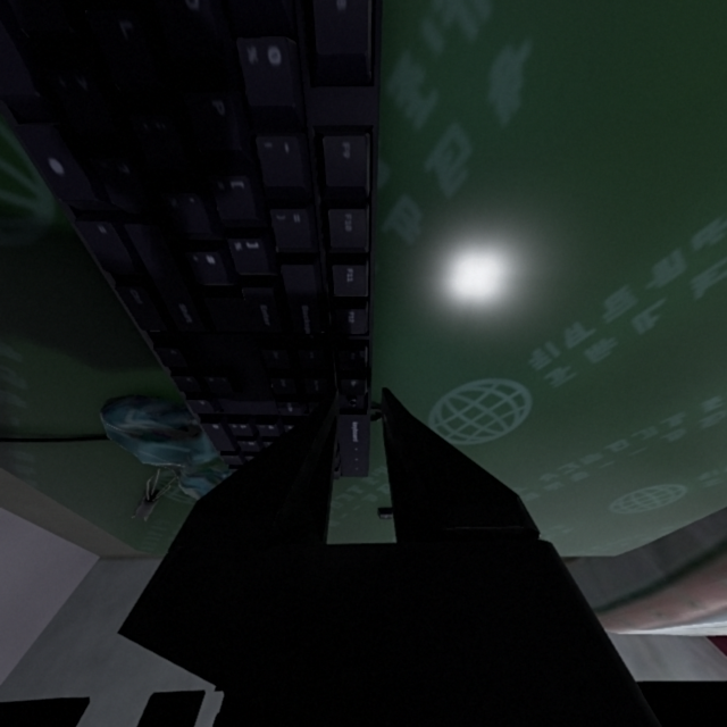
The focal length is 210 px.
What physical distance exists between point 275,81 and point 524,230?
0.115 metres

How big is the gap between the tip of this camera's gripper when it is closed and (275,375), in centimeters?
5.2

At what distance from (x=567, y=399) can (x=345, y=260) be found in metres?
0.202

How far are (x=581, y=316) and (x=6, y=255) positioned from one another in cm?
31.6

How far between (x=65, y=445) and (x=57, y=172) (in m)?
0.239

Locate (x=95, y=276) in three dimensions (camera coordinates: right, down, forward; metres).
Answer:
(-0.142, -0.046, 0.112)

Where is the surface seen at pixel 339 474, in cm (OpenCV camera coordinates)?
(-2.1, 9.5, 18.1)

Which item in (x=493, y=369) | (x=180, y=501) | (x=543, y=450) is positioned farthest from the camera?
(x=180, y=501)

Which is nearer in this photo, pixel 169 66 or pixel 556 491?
pixel 169 66

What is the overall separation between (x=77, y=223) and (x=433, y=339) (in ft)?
0.563

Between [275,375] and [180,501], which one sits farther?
[180,501]

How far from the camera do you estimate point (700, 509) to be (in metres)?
0.292

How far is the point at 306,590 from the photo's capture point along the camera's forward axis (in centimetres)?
3.3

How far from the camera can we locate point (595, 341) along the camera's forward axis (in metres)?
0.140

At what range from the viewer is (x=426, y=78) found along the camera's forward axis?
7.8 cm

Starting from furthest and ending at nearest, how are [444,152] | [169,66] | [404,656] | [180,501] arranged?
[180,501] > [444,152] > [169,66] > [404,656]

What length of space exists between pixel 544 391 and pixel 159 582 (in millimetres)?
218

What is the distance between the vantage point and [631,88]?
0.080 m

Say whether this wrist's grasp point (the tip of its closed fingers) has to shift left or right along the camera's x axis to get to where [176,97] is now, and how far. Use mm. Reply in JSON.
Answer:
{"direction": "left", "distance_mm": 58}

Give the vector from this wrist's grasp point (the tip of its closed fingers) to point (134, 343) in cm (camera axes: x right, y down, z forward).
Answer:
(-14.4, -3.1, 1.6)

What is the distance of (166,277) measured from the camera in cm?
9.4

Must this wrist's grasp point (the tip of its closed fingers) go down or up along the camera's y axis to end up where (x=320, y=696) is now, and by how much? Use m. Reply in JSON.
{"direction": "down", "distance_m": 0.024}

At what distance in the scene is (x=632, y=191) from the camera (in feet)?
0.318

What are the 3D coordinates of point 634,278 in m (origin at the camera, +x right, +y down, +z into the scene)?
(0.153, -0.048, 0.119)

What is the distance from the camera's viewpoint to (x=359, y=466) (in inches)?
7.11

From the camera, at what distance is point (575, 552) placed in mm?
384
